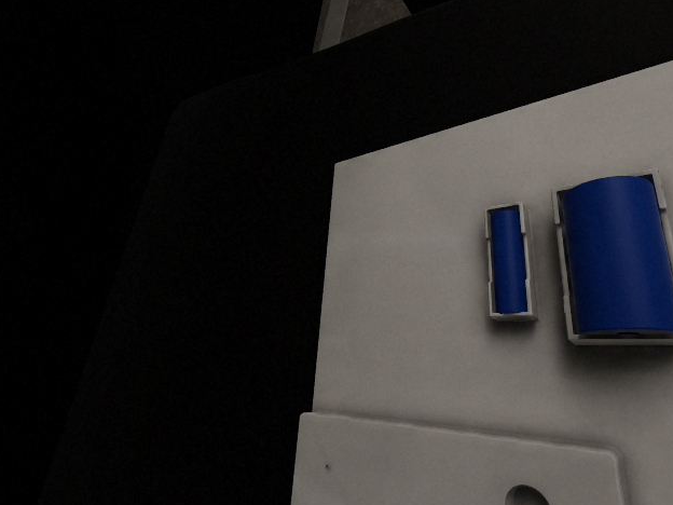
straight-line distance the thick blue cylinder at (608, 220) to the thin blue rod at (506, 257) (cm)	5
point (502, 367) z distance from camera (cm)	18
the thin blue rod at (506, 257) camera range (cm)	18
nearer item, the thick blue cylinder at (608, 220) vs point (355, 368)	thick blue cylinder at (608, 220)
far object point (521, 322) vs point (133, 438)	point (133, 438)
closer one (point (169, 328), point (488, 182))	point (488, 182)
